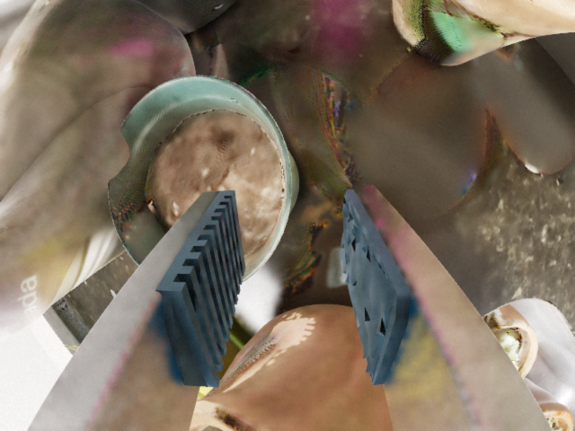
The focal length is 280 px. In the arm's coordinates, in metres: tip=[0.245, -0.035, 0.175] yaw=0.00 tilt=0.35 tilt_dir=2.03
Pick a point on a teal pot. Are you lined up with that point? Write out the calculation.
Teal pot: pixel (138, 234)
Spot straight below the gripper: (321, 200)
Error right in the image ≈ -0.086 m
Error up in the image ≈ -0.009 m
Image right, in the arm's axes = (cos(yaw), sin(yaw)) = (cos(0.00), sin(0.00)) = (1.000, 0.000)
Image up, in the arm's axes = (-sin(yaw), cos(yaw)) = (0.000, 1.000)
Move = error right × image right + error up × image up = -0.086 × (1.000, 0.000) + (-0.009) × (0.000, 1.000) = (-0.086, -0.009) m
Target = tip + move = (0.245, -0.035) + (-0.086, -0.009) = (0.159, -0.044) m
Length of the move = √((-0.086)² + (-0.009)²) = 0.086 m
Lined up (within 0.02 m)? 0.086 ≥ 0.02, so no
